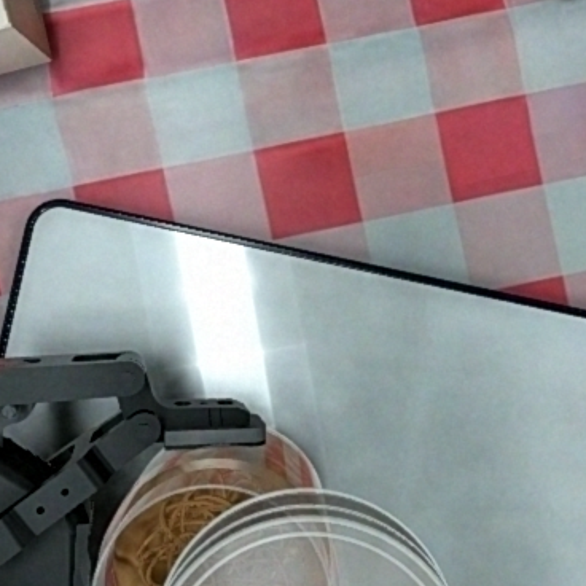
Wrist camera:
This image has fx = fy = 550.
Is pixel x=96, y=443 nearer to the point the photo was taken from than pixel x=330, y=308? (Y/N) Y
What distance separates pixel x=266, y=332 from pixel x=91, y=147? Straight line: 11.3 centimetres.
Looking at this photo, what's the depth of pixel x=303, y=290? Around 24.0 centimetres.
distance camera pixel x=91, y=147 About 24.0 centimetres.
What distance is there between pixel x=257, y=125 and pixel x=508, y=271? approx 12.9 centimetres
Pixel x=508, y=271 — depth? Estimated at 24.7 centimetres.
